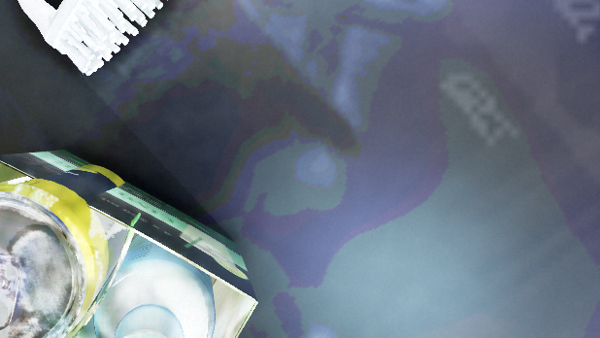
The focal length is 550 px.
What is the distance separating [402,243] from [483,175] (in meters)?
0.058

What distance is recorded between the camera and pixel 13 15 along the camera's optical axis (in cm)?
28.0

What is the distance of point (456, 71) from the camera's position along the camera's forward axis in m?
0.328

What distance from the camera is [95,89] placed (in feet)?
0.953

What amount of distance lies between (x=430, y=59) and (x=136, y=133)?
0.542 ft

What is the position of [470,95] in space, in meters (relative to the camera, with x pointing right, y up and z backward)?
(0.089, 0.039, -0.330)

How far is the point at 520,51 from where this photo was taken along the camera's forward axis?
334mm

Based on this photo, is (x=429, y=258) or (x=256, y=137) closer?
(x=256, y=137)

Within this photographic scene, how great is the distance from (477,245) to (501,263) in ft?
0.059

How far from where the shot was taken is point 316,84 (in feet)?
1.029

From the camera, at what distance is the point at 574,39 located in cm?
33.9

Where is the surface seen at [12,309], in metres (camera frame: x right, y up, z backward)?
(-0.087, -0.042, -0.151)

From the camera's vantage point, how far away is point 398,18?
1.050 feet

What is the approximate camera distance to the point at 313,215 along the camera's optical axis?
0.318 metres

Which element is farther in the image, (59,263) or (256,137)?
(256,137)

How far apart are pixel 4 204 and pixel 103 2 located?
13.7 centimetres
